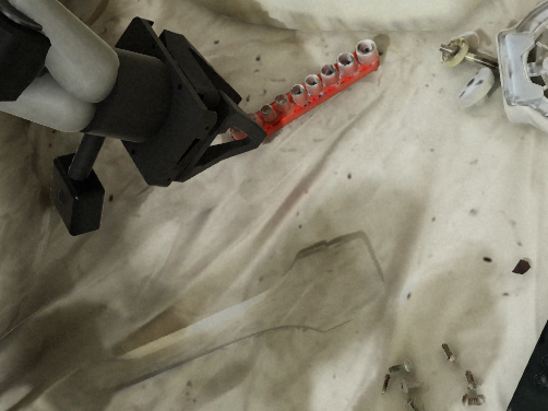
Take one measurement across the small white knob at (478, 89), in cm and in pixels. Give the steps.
True span ≈ 3.2 cm
Opposite edges: (460, 108), (493, 75)
Span in the image = √((493 − 460)² + (108 − 75)²) = 47 px
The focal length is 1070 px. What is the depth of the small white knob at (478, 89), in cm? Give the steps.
Depth = focal length × true span ÷ span in the image = 1070 × 3.2 ÷ 47 = 72.9 cm
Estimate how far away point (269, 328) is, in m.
0.709
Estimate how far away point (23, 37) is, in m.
0.611
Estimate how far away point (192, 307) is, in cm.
72.7
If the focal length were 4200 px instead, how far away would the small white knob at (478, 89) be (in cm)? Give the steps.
Depth = focal length × true span ÷ span in the image = 4200 × 3.2 ÷ 47 = 286.0 cm
